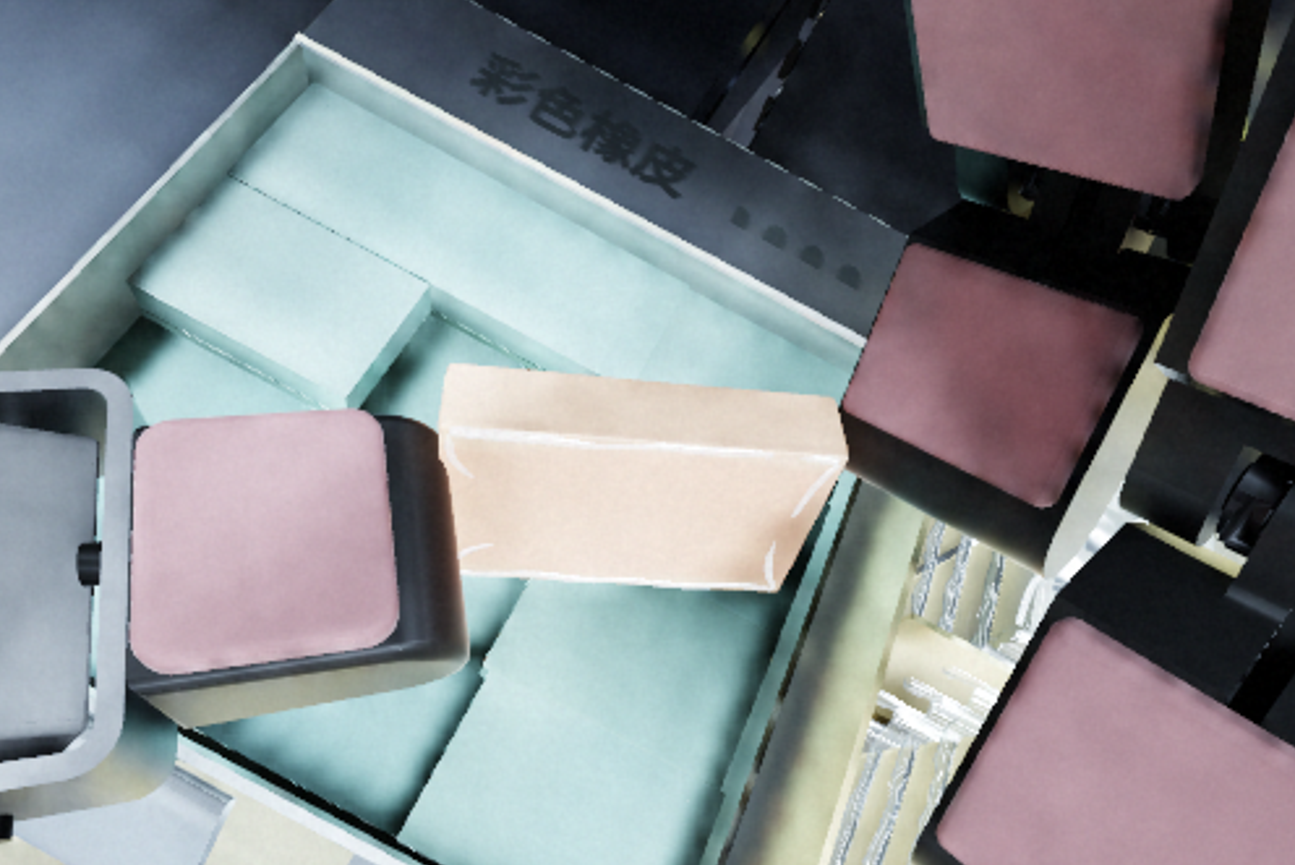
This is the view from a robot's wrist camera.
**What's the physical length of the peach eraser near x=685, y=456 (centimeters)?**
4.0 cm

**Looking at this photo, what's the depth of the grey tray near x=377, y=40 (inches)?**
6.6 in

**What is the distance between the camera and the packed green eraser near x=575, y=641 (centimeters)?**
14.0 cm

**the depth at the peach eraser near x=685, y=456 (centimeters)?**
9.0 cm

